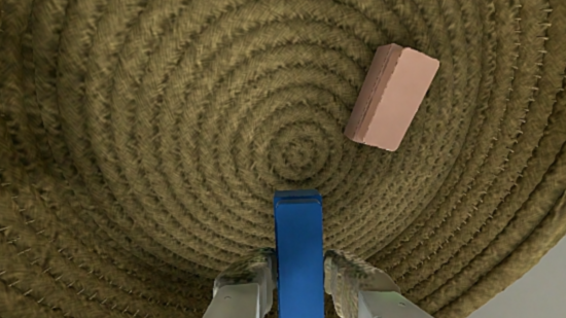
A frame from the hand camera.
The scene depth at the pink toy brick seen at (x=381, y=120) is 8.1 cm.
distance from the pink toy brick seen at (x=381, y=120) to pixel (x=331, y=111) is roughly 2.2 cm
The scene depth at pixel (x=353, y=303) is 5.8 cm.
The straight-line distance between the blue toy brick seen at (x=291, y=284) and pixel (x=110, y=175) is 8.3 cm.
Of the blue toy brick seen at (x=291, y=284) and pixel (x=462, y=266), the lower depth value goes to the blue toy brick seen at (x=291, y=284).
In this image, the depth of pixel (x=110, y=175) is roughly 8.5 cm.
